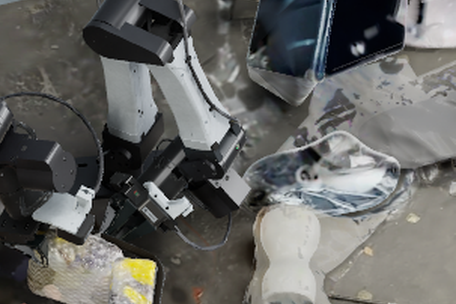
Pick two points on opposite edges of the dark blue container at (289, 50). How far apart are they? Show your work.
Real size: about 22.4 cm
Opposite edges: (251, 37), (405, 15)
Size in the image = sqrt((405 - 251)^2 + (37 - 15)^2) = 156 px
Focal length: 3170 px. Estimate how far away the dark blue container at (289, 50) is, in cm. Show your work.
Depth = focal length * real size / size in the image = 3170 * 22.4 / 156 = 455.2 cm
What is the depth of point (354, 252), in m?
4.51
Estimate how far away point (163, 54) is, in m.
4.21
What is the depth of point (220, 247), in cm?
452.0
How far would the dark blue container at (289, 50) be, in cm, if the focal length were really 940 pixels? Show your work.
Depth = focal length * real size / size in the image = 940 * 22.4 / 156 = 135.0 cm
